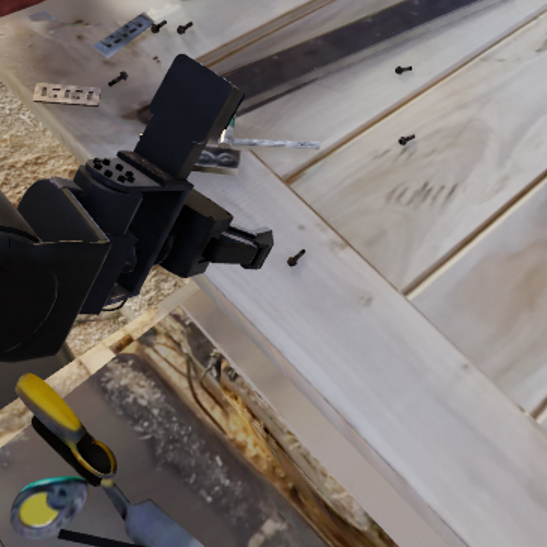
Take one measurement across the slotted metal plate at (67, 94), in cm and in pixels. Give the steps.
Physical size: about 6.7 cm
Opposite edges: (34, 92), (98, 97)
Apparent size = sqrt((98 - 34)^2 + (97 - 92)^2) = 64 px
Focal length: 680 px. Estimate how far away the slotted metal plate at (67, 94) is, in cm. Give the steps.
Depth = focal length * physical size / apparent size = 680 * 6.7 / 64 = 71.2 cm
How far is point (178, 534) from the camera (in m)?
0.72
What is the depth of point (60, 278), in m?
0.35
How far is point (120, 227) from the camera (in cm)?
42.5
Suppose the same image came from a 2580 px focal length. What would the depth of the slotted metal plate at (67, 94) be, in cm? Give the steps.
Depth = focal length * physical size / apparent size = 2580 * 6.7 / 64 = 270.1 cm
